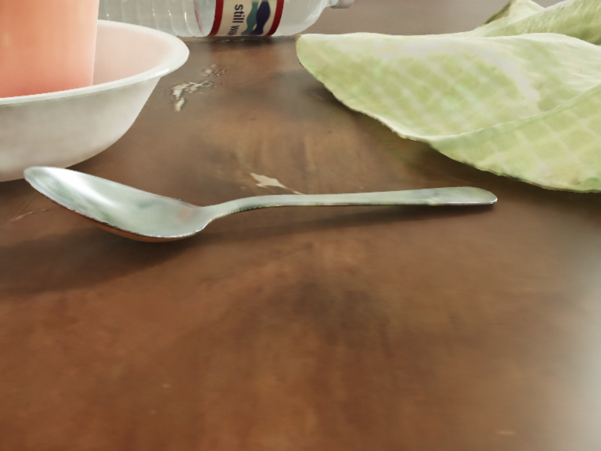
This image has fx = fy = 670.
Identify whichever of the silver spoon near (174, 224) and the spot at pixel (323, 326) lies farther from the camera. silver spoon near (174, 224)
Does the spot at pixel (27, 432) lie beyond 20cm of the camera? No.
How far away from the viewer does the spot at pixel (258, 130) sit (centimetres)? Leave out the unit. 26
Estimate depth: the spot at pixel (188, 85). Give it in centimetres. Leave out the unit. 32
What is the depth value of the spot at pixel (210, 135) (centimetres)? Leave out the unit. 25
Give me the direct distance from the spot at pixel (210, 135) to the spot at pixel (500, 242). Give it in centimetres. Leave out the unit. 12
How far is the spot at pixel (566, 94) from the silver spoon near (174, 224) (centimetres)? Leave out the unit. 16
